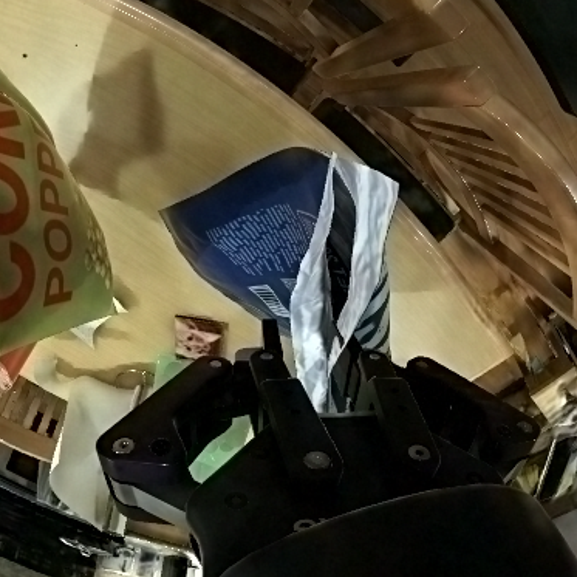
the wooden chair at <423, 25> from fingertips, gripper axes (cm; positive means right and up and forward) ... [11, 21, 9]
